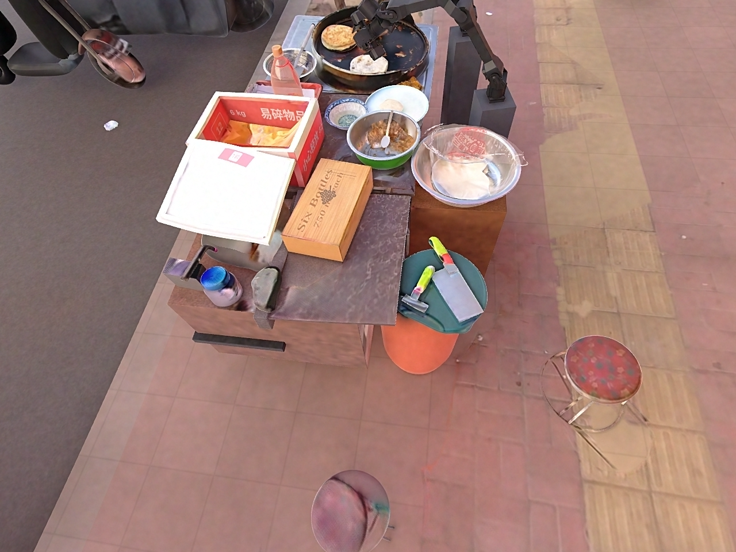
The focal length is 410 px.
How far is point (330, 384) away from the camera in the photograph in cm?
183.0

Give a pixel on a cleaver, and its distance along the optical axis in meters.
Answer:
(445,285), 1.289 meters

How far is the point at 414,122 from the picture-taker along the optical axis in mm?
1511

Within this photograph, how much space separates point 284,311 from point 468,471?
997mm

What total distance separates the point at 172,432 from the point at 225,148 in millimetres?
1238

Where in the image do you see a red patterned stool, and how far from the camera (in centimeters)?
(614,378), 150.7 centimeters

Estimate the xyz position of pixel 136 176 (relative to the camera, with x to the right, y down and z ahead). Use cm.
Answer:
(-157.5, -67.5, 278.9)

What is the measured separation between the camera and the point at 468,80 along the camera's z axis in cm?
210.2

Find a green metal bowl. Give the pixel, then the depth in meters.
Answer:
[379, 160], 1.427 meters

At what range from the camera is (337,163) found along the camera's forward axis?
4.693ft

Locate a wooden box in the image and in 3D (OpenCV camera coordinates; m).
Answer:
[319, 219], at (-0.155, -0.181, 1.309)

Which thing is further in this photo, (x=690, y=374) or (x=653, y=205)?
(x=653, y=205)

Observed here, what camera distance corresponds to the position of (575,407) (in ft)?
5.649

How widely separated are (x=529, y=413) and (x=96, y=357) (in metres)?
2.115

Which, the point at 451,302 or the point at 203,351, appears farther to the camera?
the point at 203,351

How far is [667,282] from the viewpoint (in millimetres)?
1994

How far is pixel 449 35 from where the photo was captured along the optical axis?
2.018m

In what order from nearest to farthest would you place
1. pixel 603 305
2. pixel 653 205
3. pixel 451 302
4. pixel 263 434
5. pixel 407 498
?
1. pixel 451 302
2. pixel 407 498
3. pixel 263 434
4. pixel 603 305
5. pixel 653 205

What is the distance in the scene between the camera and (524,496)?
61.53 inches

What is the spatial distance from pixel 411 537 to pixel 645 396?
3.701ft

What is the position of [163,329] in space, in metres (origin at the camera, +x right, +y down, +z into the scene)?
(-1.020, 0.268, 2.046)
